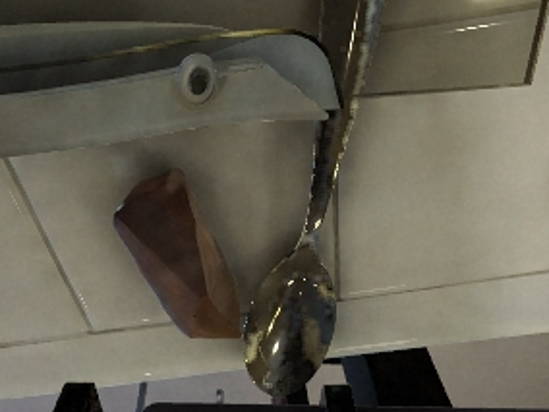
Question: The small brown block located at <155, 221> or the silver spoon located at <304, 285>: which one is farther away from the camera?
Answer: the silver spoon

Question: Along the viewing direction, how far away is the point at <126, 171>? Round it.
Answer: 0.17 m

Question: More than 0.3 m between the camera and the point at <248, 219>? (Y/N)
Answer: N

Question: The point at <432, 304> vs the point at <138, 411>: is the first one nearer the camera? (Y/N)
Answer: Y

Question: I need to know: is the point at <495, 244> over 0.3 m from the camera? (Y/N)
Answer: N

Question: Estimate the distance between the camera and the point at <356, 306>. Round it.
Answer: 0.21 m

